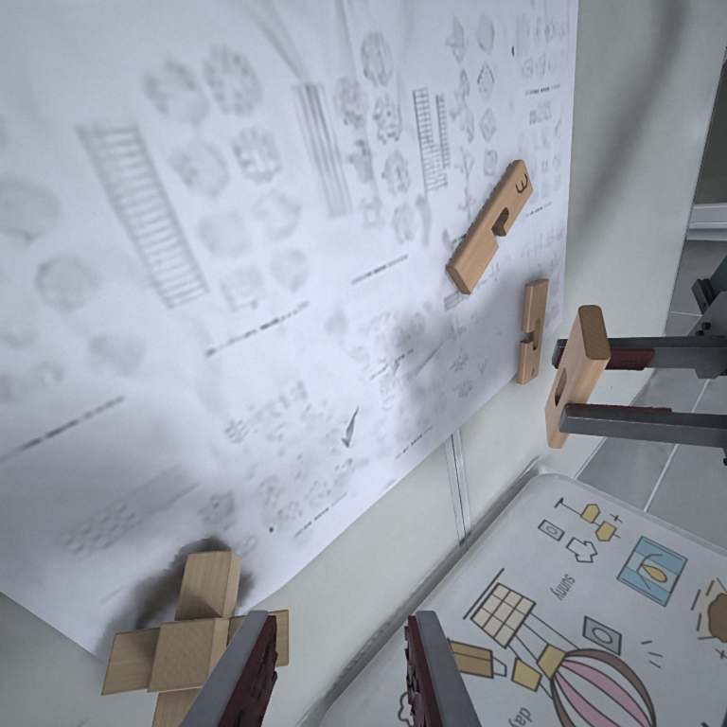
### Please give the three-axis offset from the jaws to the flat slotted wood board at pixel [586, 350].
Should be 0.092 m to the right, 0.083 m up and 0.037 m forward.

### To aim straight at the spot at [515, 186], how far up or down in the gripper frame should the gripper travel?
Nudge it 0.208 m up.

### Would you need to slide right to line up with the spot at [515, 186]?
yep

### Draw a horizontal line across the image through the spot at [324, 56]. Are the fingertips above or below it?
In the image, the fingertips are below the spot at [324, 56].

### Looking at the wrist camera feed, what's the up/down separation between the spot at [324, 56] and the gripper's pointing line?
Should be 0.206 m up.

